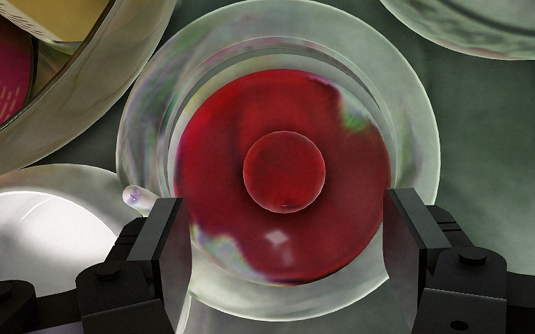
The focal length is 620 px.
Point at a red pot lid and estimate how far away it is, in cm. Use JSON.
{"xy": [306, 185], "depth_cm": 19.1}
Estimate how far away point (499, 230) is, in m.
0.297
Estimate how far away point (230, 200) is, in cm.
20.9
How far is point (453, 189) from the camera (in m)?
0.297
